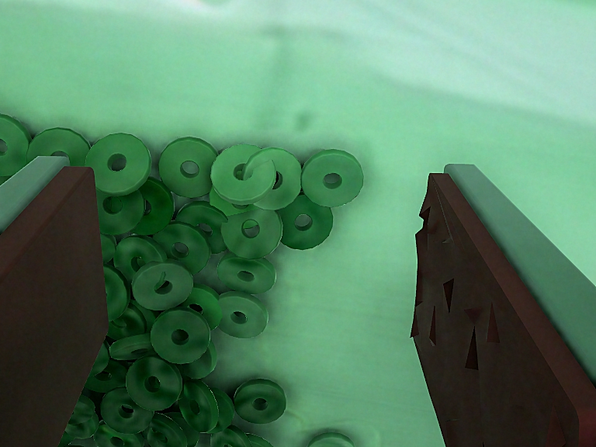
pixel (372, 321) L-R distance from jaws (inches) = right by 0.8
the green ring at (194, 185) L-R distance from jaws (inches) = left by 0.4
pixel (228, 64) L-R distance from jaws (inches) = left by 0.2
pixel (71, 117) L-R distance from jaws (inches) = left by 1.2
